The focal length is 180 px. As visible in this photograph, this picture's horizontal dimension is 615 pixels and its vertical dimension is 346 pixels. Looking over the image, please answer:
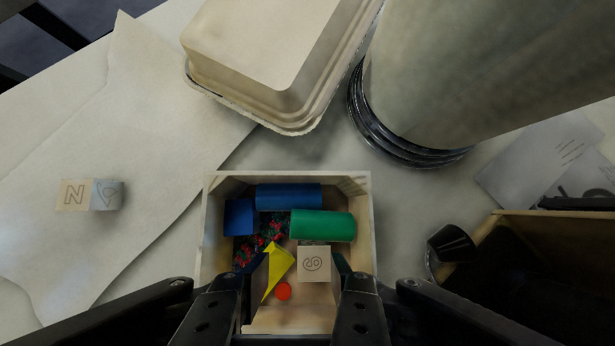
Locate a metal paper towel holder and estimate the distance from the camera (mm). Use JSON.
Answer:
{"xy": [451, 155], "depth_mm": 192}

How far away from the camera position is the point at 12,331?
172 millimetres

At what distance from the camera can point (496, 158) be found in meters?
0.213

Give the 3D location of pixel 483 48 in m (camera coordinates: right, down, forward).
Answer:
(0.080, -0.057, 0.083)

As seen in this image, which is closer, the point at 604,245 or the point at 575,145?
the point at 604,245

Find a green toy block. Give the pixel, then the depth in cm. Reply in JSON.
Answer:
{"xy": [339, 223], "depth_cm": 15.9}

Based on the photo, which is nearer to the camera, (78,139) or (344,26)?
(344,26)

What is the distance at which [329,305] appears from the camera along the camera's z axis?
17.8cm

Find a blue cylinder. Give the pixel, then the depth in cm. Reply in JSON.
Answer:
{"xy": [286, 193], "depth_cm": 16.6}

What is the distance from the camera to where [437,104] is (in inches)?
4.73

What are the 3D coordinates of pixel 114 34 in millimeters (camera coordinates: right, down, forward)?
(-236, -168, 221)

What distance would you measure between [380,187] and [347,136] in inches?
2.73

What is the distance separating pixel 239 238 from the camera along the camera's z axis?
188 millimetres

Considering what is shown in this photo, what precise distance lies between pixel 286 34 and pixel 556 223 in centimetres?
27.8

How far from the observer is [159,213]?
19.1 cm

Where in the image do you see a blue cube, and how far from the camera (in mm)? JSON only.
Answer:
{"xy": [239, 210], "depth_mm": 166}

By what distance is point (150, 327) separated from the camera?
0.221ft

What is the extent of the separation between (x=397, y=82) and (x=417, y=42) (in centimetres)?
3.0

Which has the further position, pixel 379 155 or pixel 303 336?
pixel 379 155

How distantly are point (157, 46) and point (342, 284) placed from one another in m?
0.312

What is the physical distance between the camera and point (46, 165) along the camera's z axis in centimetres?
19.9
